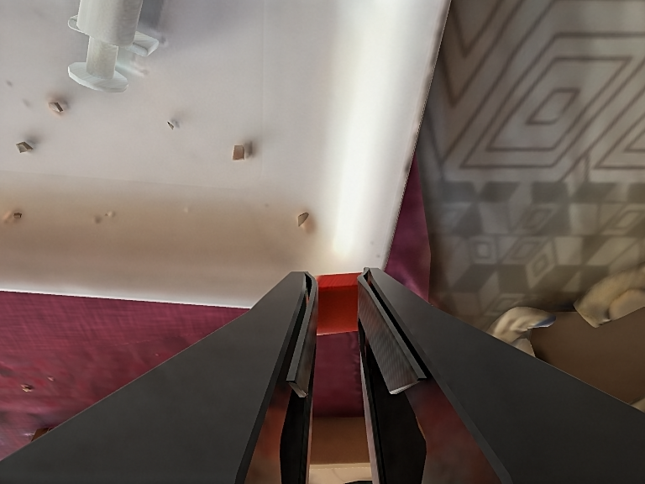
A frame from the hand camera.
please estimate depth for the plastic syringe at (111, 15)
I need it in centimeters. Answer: Its depth is about 11.1 centimetres.
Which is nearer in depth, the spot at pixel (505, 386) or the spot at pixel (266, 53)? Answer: The spot at pixel (505, 386), it seems.
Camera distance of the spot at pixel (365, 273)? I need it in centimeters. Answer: Around 10.0 centimetres.
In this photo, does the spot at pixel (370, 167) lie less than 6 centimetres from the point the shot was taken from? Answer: no
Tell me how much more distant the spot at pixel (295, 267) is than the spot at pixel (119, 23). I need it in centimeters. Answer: Just about 6.1 centimetres.
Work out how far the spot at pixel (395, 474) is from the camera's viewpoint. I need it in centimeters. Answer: 8.3 centimetres.
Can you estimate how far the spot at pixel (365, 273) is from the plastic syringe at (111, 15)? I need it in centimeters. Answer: I get 8.8 centimetres.
